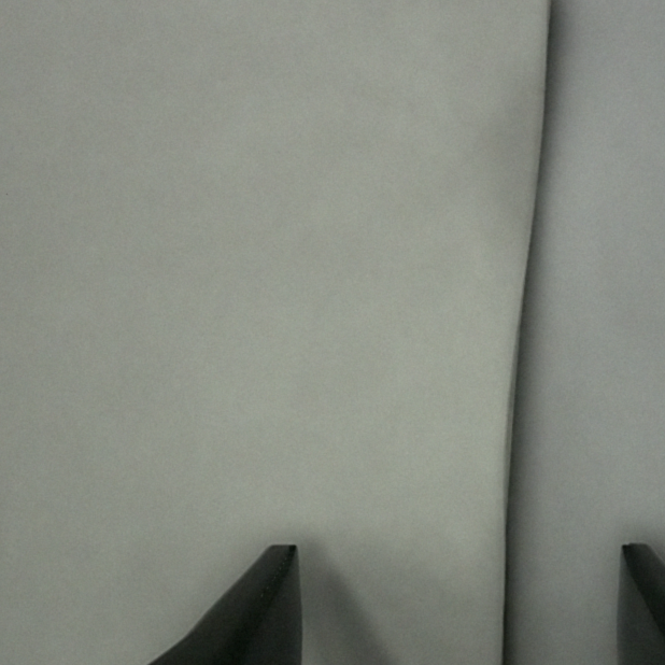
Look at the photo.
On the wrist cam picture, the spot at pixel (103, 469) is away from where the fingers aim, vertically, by 22 mm up.
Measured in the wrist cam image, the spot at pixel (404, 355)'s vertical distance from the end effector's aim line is 37 mm up.
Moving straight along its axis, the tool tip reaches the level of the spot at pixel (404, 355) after 6 mm.
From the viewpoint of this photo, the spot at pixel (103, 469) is 137 mm away.
